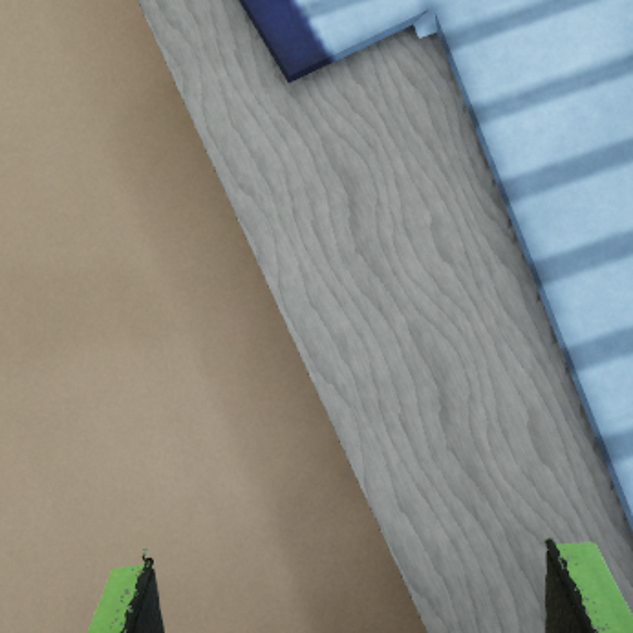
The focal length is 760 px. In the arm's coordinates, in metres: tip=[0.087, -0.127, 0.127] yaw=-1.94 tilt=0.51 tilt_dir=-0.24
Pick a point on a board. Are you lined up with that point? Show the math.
Board: at (439, 432)
Where the gripper would land: (375, 506)
Offset right in the image ≈ 0.023 m
Offset up in the image ≈ 0.027 m
Image right, in the arm's axes = (cos(yaw), sin(yaw)) = (cos(-1.94), sin(-1.94)) = (-0.361, -0.933)
Image up, in the arm's axes = (-sin(yaw), cos(yaw)) = (0.933, -0.361)
Move = offset right × image right + offset up × image up = 0.023 × (-0.361, -0.933) + 0.027 × (0.933, -0.361) = (0.017, -0.031) m
Goal = tip + move = (0.087, -0.127) + (0.017, -0.031) = (0.104, -0.158) m
Distance to move = √(0.017² + (-0.031)²) = 0.035 m
Lined up (within 0.02 m)? 0.035 ≥ 0.02, so no
